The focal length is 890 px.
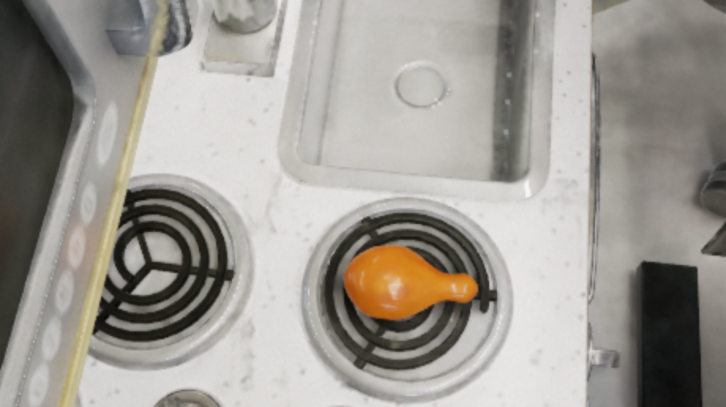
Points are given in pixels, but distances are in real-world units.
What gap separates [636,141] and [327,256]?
78.2cm

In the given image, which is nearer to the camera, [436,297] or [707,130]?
[436,297]

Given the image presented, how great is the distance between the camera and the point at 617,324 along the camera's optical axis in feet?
3.714

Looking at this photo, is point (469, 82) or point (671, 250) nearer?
point (469, 82)

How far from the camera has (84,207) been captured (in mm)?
307

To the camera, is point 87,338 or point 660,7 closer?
point 87,338

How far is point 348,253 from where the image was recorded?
1.886 feet

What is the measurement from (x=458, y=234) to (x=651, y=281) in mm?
628

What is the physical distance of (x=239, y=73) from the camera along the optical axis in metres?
0.636

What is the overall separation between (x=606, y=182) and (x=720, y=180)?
140mm

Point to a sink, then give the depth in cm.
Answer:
(428, 5), 74.0 cm

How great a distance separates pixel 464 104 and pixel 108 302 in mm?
315

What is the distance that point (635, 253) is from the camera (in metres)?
1.169

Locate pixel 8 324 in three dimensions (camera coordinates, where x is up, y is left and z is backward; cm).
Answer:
(-3.8, 11.2, -27.7)

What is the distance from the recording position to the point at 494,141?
68.8 cm

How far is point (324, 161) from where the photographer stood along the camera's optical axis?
685 mm

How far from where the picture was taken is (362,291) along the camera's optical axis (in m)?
0.524

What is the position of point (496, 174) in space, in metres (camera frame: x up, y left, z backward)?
(0.022, -0.101, -0.677)
